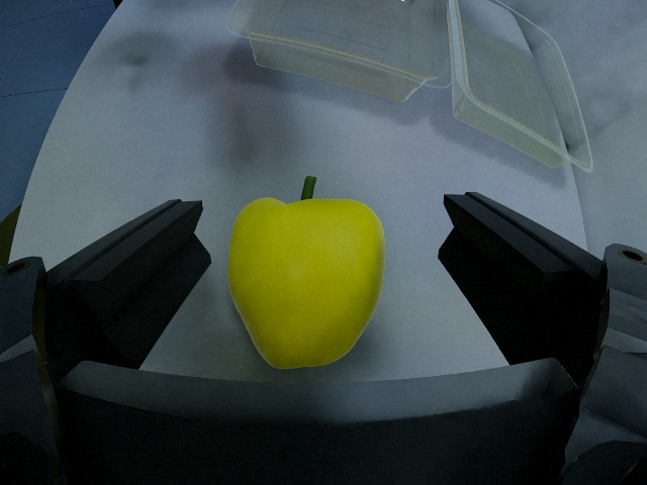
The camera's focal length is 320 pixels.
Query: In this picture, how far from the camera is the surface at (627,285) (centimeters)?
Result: roughly 2.9 centimeters
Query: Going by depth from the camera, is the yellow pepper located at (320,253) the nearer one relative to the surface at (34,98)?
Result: yes
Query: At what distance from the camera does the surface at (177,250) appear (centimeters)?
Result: roughly 8.8 centimeters
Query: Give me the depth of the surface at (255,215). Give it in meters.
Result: roughly 0.134 meters
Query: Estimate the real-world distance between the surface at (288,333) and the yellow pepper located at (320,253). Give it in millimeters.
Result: roughly 37 millimeters
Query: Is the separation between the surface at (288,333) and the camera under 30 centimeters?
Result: yes
